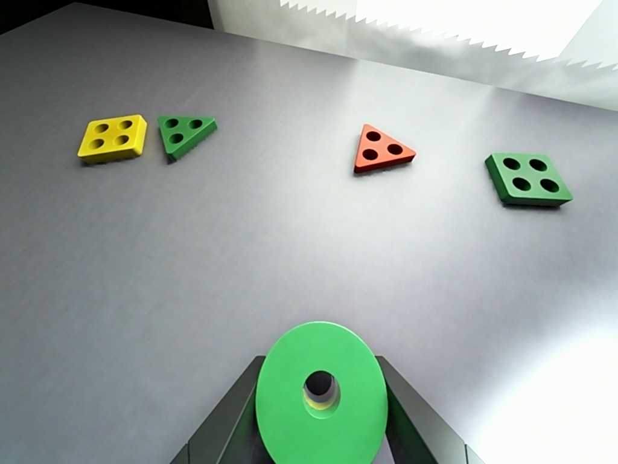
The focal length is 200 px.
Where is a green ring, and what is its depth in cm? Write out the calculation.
Position in the image: (341, 354)
Endpoints: (255, 392), (386, 392)
Size in pixels = 386 − 255 = 131 px
Actual size ≈ 4.4 cm
Depth = focal length × actual size / size in pixels = 200 × 4.4 / 131 = 6.7 cm
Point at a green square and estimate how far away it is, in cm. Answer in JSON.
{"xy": [521, 169], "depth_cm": 15.4}
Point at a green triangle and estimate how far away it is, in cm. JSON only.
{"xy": [185, 127], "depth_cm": 17.7}
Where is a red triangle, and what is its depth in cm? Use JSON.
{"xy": [369, 147], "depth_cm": 16.6}
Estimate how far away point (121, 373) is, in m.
0.106
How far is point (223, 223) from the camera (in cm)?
14.5
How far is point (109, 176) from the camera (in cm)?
16.5
